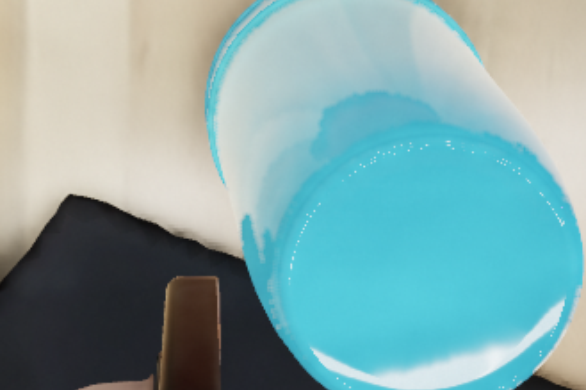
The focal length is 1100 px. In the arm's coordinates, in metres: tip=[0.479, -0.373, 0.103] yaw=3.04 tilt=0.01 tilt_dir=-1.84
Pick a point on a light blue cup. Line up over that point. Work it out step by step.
Light blue cup: pixel (367, 86)
Spot straight below the gripper: (415, 284)
Offset right in the image: about -0.006 m
Offset up in the image: about 0.029 m
Image right, in the arm's axes = (cos(yaw), sin(yaw)) = (cos(3.04), sin(3.04)) = (-0.995, 0.101)
Image up, in the arm's axes = (-sin(yaw), cos(yaw)) = (-0.101, -0.995)
Move = offset right * image right + offset up * image up = -0.006 * (-0.995, 0.101) + 0.029 * (-0.101, -0.995) = (0.003, -0.029) m
Target = tip + move = (0.479, -0.373) + (0.003, -0.029) = (0.482, -0.402) m
Length of the move = sqrt(0.003^2 + (-0.029)^2) = 0.029 m
Lined up before the move (within 0.02 m)? 0.029 >= 0.02, so no
